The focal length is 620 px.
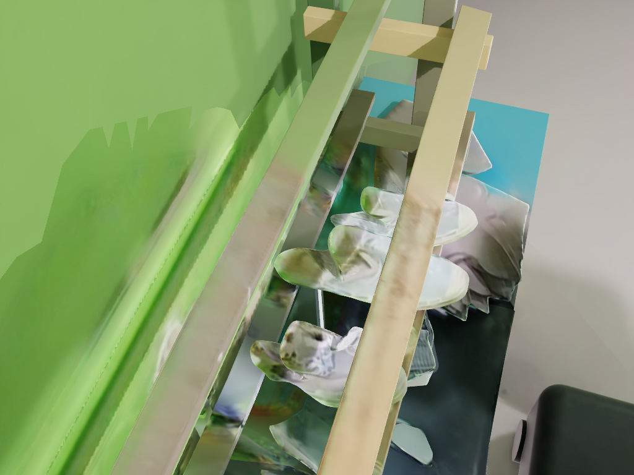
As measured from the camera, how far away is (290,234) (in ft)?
2.910

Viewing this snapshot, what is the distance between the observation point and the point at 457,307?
100.2 cm

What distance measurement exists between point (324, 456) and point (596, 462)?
3.231 feet

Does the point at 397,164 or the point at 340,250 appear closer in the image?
the point at 340,250

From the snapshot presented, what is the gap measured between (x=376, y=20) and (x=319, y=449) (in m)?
0.605

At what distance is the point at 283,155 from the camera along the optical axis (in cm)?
69.4

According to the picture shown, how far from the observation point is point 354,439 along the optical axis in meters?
0.509

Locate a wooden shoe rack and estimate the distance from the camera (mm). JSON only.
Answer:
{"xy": [451, 69], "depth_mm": 766}

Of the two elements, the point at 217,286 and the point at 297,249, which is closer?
the point at 217,286

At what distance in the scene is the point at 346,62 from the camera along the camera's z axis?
78.3cm

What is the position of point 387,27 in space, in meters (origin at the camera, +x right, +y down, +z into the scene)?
(0.099, -0.294, 0.865)

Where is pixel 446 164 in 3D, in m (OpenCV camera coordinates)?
(0.142, -0.080, 0.678)

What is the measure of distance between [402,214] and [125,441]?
338 millimetres

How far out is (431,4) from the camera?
0.839m

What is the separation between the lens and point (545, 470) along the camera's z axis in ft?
4.137

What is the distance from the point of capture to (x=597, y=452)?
1271 mm

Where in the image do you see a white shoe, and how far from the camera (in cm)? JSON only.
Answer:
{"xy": [348, 273], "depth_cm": 78.6}

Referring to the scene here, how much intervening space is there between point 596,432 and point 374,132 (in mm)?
806

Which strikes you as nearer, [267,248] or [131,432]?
[131,432]
